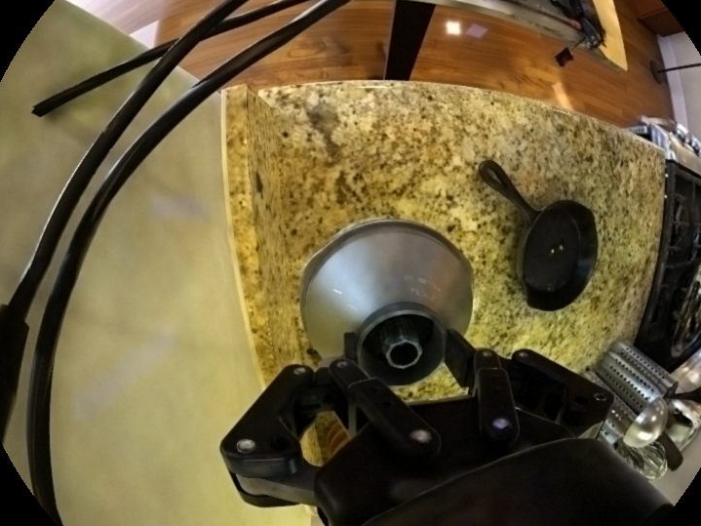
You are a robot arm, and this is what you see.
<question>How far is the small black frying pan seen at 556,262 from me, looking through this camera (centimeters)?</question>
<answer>Looking through the camera, the small black frying pan seen at 556,262 is about 32.3 centimeters away.</answer>
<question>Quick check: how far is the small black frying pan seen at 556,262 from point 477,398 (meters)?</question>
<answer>The direct distance between the small black frying pan seen at 556,262 and point 477,398 works out to 0.349 meters.</answer>
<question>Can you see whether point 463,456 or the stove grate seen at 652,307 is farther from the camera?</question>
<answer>Of point 463,456 and the stove grate seen at 652,307, the one sitting further away is the stove grate seen at 652,307.</answer>
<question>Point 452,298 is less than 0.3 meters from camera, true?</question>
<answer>yes</answer>
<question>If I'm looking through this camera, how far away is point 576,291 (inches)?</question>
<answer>Relative to the camera, point 576,291 sits at a depth of 12.3 inches.</answer>
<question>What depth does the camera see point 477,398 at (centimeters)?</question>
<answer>The z-distance from the camera to point 477,398 is 8.6 centimeters.</answer>
